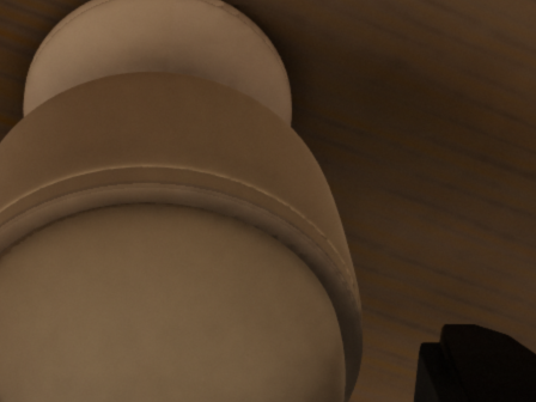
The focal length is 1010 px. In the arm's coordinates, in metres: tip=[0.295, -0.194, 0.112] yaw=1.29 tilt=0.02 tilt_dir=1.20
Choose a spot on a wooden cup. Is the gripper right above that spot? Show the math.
Wooden cup: at (156, 62)
Where the gripper would land: (169, 249)
Error right in the picture ≈ -0.002 m
Error up in the picture ≈ 0.013 m
Picture right, in the arm's axes = (cos(yaw), sin(yaw)) = (cos(1.29), sin(1.29)) = (0.277, 0.961)
Picture up, in the arm's axes = (-sin(yaw), cos(yaw)) = (-0.961, 0.277)
Move = error right × picture right + error up × picture up = -0.002 × (0.277, 0.961) + 0.013 × (-0.961, 0.277) = (-0.013, 0.002) m
New position = tip + move = (0.295, -0.194) + (-0.013, 0.002) = (0.282, -0.192) m
Distance to move = √((-0.013)² + 0.002²) = 0.013 m
Lined up (within 0.02 m)? 0.013 < 0.02, so yes
